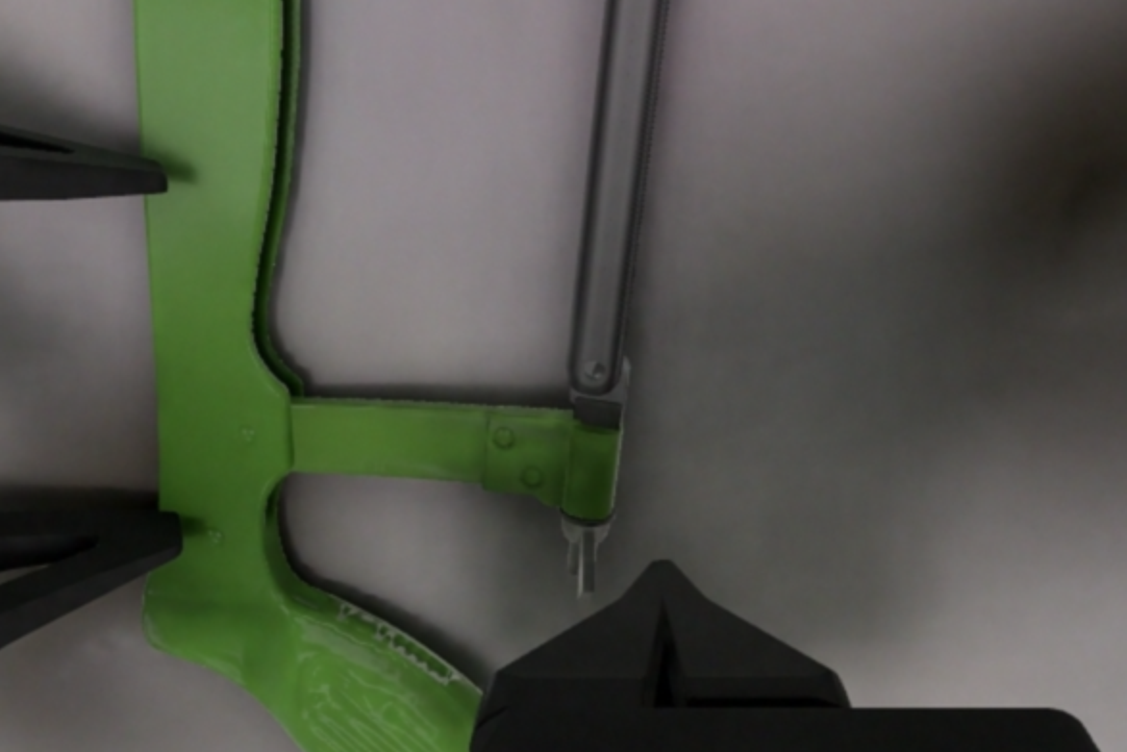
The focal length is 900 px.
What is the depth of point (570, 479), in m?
0.181
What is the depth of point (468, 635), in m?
0.217
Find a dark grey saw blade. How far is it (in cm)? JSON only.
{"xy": [601, 285], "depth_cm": 17.3}
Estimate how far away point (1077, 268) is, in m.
0.193
